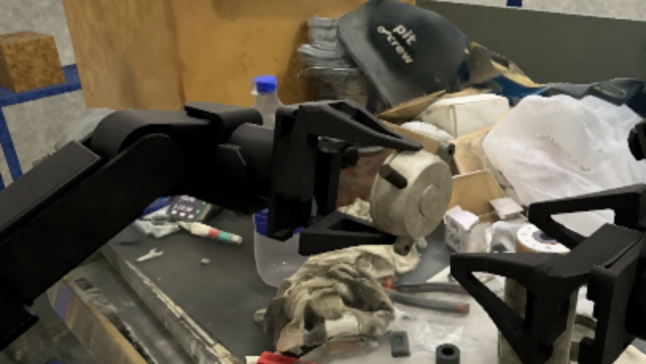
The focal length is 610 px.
**Relative to the camera, is the grey metal end cap @ (412,210) nearer than the spot at (202,77)?
1) Yes
2) No**
1)

**Is the spot at (502,282) nearer the camera than the spot at (368,345), or is it the reverse?
1) the spot at (368,345)
2) the spot at (502,282)**
1)

**Tell me if the spot at (94,58) is farther away than the spot at (291,298).
1) Yes
2) No**
1)

**how far away is the spot at (368,256) from the camera in this shot
1) 756mm
2) 505mm**
1)

**Taking 200mm as the threshold, is the spot at (258,170) beyond it from the camera?
1) No
2) Yes**
2)

